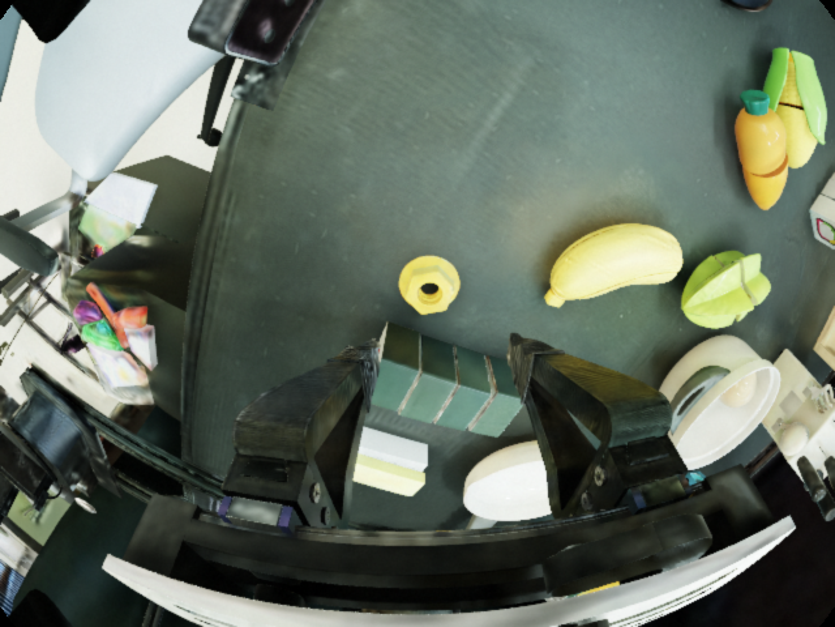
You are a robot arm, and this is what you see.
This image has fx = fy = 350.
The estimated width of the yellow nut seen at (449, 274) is 3.4cm.
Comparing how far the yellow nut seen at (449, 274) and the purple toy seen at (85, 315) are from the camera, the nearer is the yellow nut.
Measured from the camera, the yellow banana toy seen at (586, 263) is 16.0cm away.
